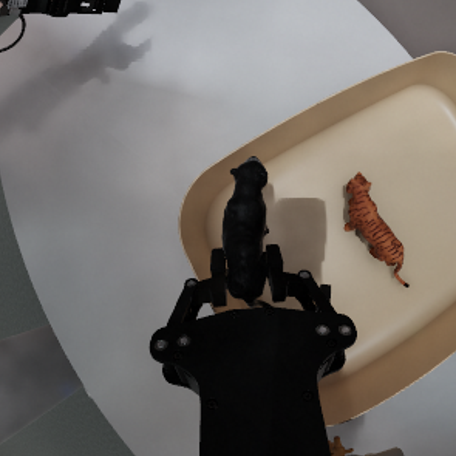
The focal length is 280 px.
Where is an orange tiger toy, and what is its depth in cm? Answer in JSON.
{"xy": [387, 243], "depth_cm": 21.5}
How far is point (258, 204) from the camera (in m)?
0.16
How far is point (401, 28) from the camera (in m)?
0.26
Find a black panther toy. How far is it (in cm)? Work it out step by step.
Pixel: (240, 245)
Edges: (243, 162), (246, 304)
Apparent size = √((246 - 243)² + (304 - 162)²) = 142 px
Physical size ≈ 8.4 cm
Distance = focal length × physical size / apparent size = 280 × 8.4 / 142 = 16.6 cm
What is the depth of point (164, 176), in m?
0.30
